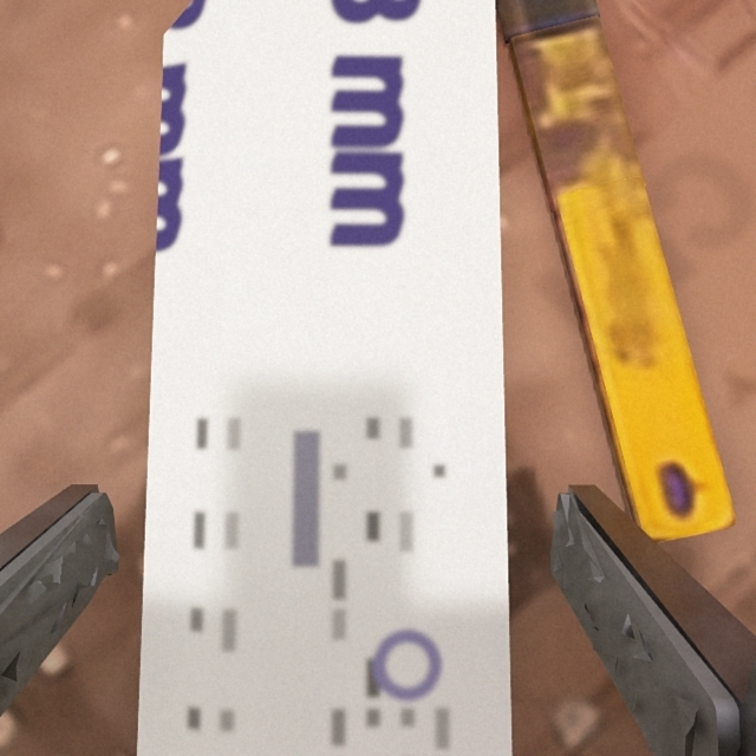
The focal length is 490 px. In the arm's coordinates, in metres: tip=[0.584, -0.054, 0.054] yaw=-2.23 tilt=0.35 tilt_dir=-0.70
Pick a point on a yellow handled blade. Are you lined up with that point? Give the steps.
Yellow handled blade: at (662, 480)
Spot straight below the gripper: (343, 501)
Error right in the picture ≈ 0.070 m
Error up in the picture ≈ 0.005 m
Picture right, in the arm's axes = (cos(yaw), sin(yaw)) = (cos(-2.23), sin(-2.23)) = (-0.612, -0.790)
Picture up, in the arm's axes = (-sin(yaw), cos(yaw)) = (0.790, -0.612)
Move = error right · picture right + error up · picture up = 0.070 · (-0.612, -0.790) + 0.005 · (0.790, -0.612) = (-0.039, -0.058) m
New position = tip + move = (0.584, -0.054) + (-0.039, -0.058) = (0.545, -0.112) m
Length of the move = √((-0.039)² + (-0.058)²) = 0.070 m
Lined up (within 0.02 m)? 0.070 ≥ 0.02, so no
